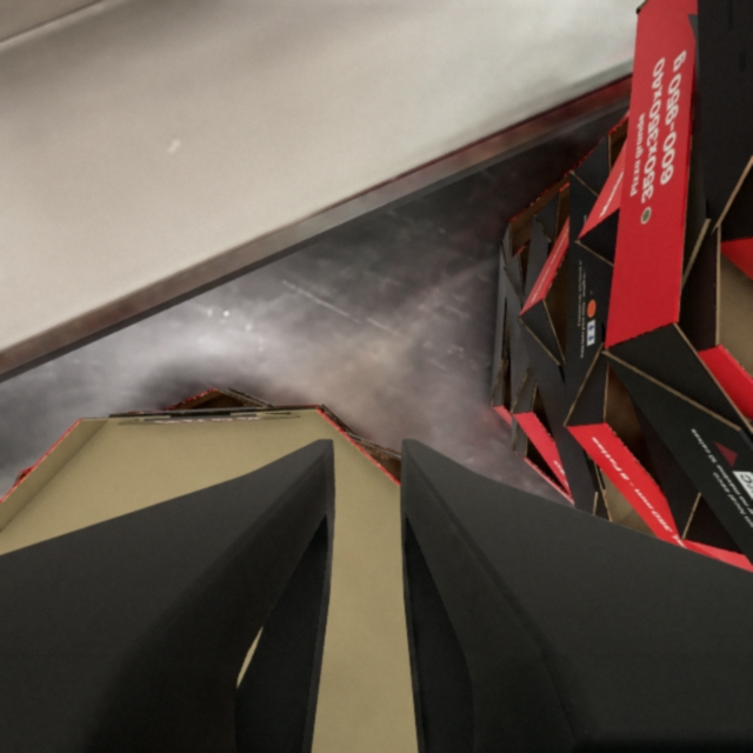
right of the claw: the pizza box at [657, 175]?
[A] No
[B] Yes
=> [B] Yes
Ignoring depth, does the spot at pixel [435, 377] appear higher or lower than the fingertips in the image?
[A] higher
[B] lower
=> [A] higher
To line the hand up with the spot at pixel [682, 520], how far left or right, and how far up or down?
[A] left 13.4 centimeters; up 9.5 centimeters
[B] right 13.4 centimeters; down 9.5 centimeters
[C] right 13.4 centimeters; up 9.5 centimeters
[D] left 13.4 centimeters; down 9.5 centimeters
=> [B] right 13.4 centimeters; down 9.5 centimeters
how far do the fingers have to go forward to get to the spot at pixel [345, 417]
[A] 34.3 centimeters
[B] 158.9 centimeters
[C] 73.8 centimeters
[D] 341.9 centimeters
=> [A] 34.3 centimeters
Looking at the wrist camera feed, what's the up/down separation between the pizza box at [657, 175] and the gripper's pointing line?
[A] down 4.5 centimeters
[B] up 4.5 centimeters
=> [B] up 4.5 centimeters
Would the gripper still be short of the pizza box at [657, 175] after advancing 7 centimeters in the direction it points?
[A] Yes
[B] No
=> [A] Yes
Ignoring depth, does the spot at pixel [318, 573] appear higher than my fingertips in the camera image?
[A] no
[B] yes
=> [A] no
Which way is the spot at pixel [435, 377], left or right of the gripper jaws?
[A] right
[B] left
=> [A] right
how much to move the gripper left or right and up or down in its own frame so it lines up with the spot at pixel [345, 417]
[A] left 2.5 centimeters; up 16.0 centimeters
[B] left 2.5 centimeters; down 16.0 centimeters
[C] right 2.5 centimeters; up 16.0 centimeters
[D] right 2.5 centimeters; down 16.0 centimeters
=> [B] left 2.5 centimeters; down 16.0 centimeters
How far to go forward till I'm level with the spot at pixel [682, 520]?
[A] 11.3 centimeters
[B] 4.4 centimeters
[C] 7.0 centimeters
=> [A] 11.3 centimeters
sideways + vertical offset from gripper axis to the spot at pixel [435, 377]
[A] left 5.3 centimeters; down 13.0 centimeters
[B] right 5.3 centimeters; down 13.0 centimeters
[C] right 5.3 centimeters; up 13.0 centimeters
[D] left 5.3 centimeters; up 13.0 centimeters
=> [B] right 5.3 centimeters; down 13.0 centimeters
